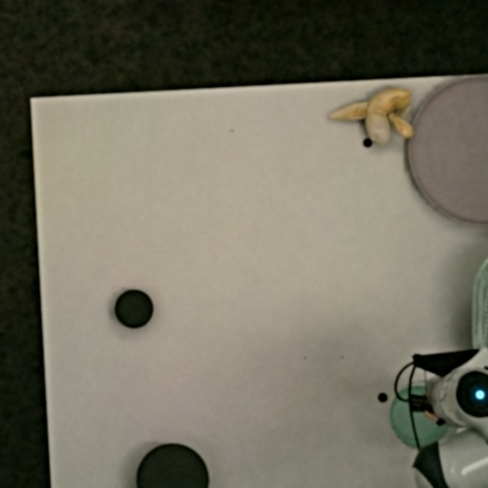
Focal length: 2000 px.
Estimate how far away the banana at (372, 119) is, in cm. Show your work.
Real span ~ 7.7 cm
Endpoints: (368, 102), (378, 145)
Span in the image = sqrt((378 - 368)**2 + (145 - 102)**2) = 44 px
Distance = focal length * real span / span in the image = 2000 * 7.7 / 44 = 350.0 cm
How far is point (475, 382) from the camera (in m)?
2.916
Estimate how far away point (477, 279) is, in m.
3.360
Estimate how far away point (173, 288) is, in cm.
345.4
